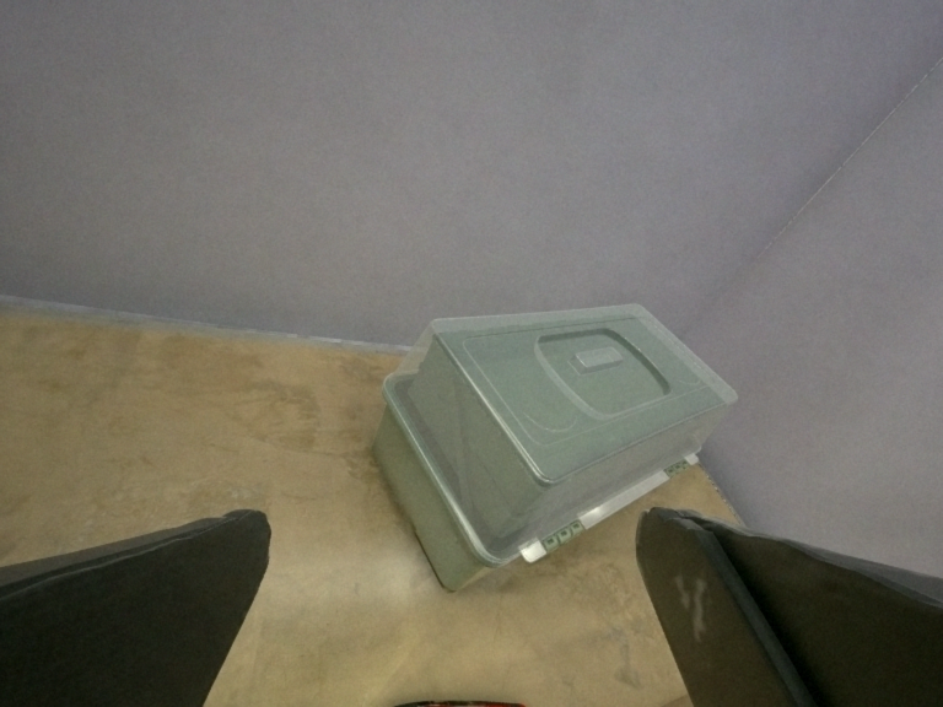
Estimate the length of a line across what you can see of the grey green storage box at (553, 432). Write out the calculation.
Physical size ≈ 24.8 cm
Edge pixels: (482, 315), (605, 517)
Apparent size = √((605 - 482)² + (517 - 315)²) = 237 px
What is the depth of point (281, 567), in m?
0.41
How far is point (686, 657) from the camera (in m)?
0.07
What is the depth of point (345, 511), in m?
0.48
